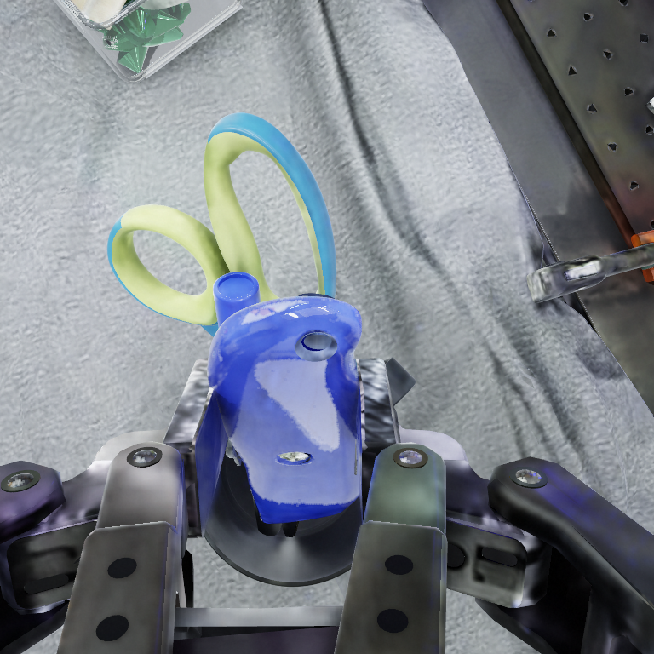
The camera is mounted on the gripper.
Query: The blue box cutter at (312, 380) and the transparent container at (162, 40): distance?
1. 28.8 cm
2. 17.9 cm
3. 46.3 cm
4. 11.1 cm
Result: 1
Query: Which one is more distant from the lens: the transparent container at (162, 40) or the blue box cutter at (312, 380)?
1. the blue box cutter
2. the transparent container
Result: 2
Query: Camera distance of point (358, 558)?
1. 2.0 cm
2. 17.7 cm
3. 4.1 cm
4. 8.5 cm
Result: 4
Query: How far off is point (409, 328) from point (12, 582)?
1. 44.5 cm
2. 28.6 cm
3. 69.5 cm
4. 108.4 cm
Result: 2
